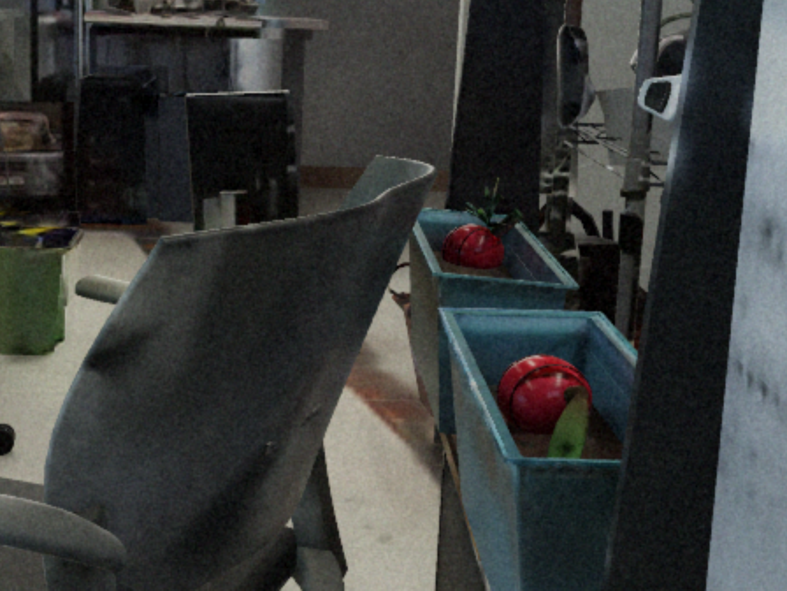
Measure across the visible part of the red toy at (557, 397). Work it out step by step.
Real size ≈ 4.4 cm
Endpoints: (527, 432), (580, 372)
Size in pixels = sqrt((580 - 527)^2 + (432 - 372)^2) = 80 px
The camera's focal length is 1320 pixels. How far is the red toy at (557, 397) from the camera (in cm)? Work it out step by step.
Distance from the camera = focal length * real size / size in pixels = 1320 * 4.4 / 80 = 72.6 cm
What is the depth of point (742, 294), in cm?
49.3
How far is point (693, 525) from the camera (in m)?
0.523
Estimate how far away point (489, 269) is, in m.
1.095
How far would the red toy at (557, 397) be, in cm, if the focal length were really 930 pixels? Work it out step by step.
Distance from the camera = focal length * real size / size in pixels = 930 * 4.4 / 80 = 51.2 cm
